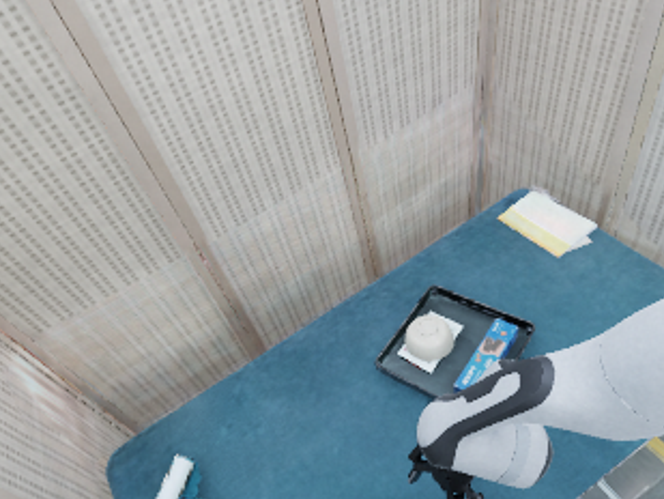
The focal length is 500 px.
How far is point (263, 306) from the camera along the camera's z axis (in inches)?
62.68

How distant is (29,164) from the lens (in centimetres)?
102.9

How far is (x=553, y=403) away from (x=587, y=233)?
3.221 ft

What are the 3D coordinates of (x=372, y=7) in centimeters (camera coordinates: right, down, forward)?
(9.7, -54.9, 126.3)

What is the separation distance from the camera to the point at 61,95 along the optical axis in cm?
99.6

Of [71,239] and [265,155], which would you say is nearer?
[71,239]

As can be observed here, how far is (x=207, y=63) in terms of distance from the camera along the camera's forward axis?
110.9cm

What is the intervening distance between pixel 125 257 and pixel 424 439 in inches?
35.66

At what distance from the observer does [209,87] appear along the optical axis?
113.6 centimetres

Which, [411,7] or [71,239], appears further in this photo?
[411,7]

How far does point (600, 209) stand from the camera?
1.48 m

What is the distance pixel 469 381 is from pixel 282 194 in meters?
0.70

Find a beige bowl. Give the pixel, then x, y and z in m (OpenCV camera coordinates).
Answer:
(432, 345), at (0.235, 0.231, 1.139)

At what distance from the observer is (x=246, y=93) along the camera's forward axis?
1.19m

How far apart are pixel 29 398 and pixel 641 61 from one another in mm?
1591

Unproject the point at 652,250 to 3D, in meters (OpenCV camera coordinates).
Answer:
(0.887, 0.017, 1.398)

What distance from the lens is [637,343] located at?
1.432 feet
